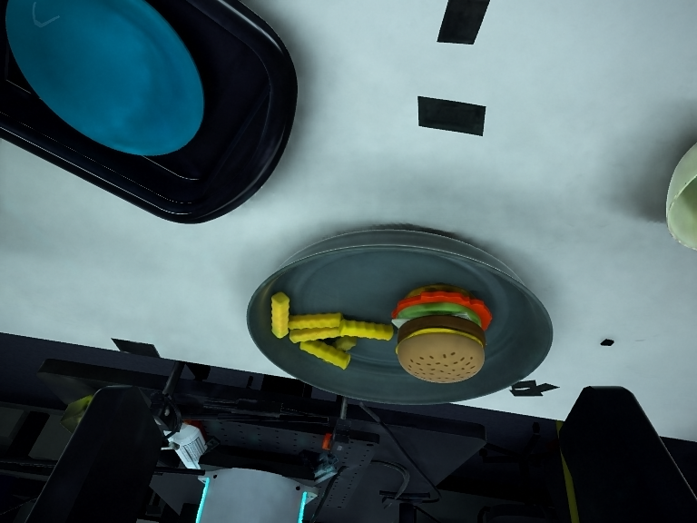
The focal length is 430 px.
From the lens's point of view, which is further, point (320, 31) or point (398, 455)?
point (398, 455)

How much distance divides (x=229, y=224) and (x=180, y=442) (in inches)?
14.66

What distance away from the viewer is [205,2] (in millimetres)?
175

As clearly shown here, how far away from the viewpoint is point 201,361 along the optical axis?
51.9 centimetres

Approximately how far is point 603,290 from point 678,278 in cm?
4.9

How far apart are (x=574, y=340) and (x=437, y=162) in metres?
0.242

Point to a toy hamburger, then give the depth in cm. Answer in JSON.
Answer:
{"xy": [430, 333], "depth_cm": 31.5}

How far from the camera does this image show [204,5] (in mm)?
176

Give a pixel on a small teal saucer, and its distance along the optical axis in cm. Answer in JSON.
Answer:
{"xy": [93, 82], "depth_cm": 23.6}

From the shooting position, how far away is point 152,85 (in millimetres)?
234

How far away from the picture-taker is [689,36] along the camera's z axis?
193mm

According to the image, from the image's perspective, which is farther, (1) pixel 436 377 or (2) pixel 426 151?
(1) pixel 436 377

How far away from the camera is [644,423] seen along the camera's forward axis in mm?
72

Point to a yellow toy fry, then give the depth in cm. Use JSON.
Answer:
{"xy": [369, 329], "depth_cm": 38.2}

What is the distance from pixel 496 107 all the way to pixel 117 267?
1.109ft

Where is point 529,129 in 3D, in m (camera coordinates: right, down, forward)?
(0.100, -0.073, 0.236)

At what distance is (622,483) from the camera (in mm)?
70

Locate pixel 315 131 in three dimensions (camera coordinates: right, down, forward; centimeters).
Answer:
(-2.0, -7.7, 25.2)

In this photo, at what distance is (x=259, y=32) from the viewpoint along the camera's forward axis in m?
0.183

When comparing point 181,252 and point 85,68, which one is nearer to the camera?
point 85,68
